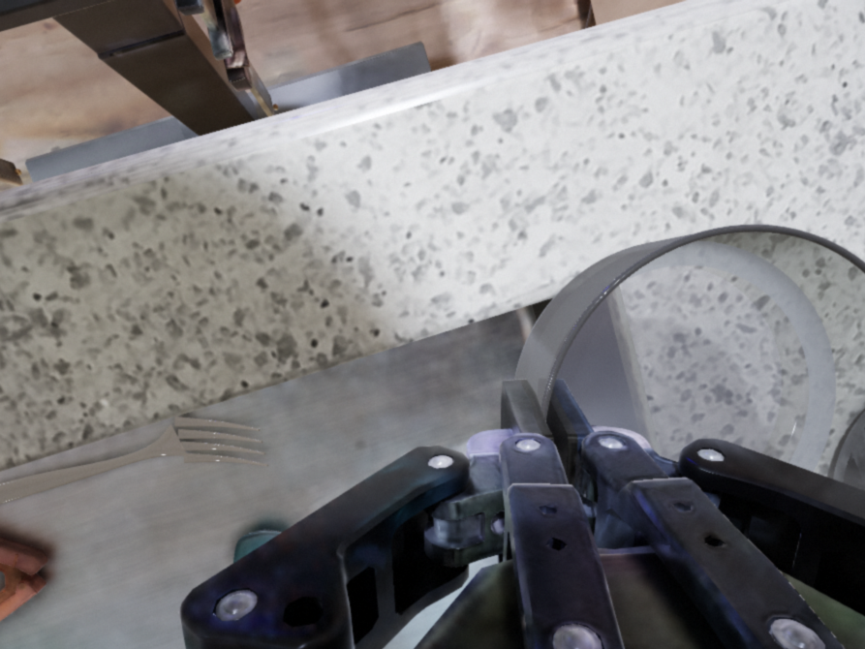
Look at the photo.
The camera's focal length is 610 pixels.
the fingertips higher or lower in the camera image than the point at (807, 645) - higher
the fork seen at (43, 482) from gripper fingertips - 327mm
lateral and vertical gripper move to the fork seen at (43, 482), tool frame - left: 253mm and down: 117mm
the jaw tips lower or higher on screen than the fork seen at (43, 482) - higher
